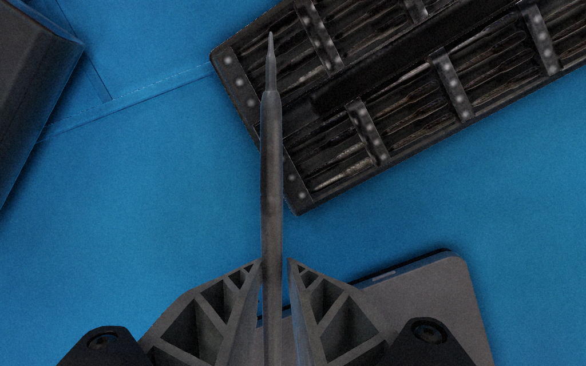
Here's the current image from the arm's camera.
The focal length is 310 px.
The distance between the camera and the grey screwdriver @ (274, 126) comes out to 10 cm.
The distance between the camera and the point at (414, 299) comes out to 15 cm.
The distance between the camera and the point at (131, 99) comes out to 13 cm.
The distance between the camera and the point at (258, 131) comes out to 13 cm.
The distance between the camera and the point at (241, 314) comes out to 7 cm.
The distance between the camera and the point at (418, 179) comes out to 15 cm.
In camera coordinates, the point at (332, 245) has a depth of 16 cm.
